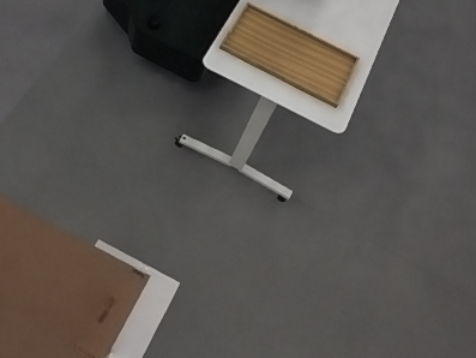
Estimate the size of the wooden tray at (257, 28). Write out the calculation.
True span ≈ 48.6 cm
Edge pixels: (235, 25), (346, 81)
Span in pixels = √((346 - 235)² + (81 - 25)²) = 124 px
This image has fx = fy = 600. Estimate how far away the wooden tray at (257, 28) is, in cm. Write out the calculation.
Distance = focal length × true span / span in pixels = 600 × 48.6 / 124 = 235.2 cm
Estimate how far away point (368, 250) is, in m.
2.863
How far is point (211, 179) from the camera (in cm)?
291.8
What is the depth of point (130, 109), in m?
3.043
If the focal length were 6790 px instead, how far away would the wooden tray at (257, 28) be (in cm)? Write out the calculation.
Distance = focal length × true span / span in pixels = 6790 × 48.6 / 124 = 2661.2 cm
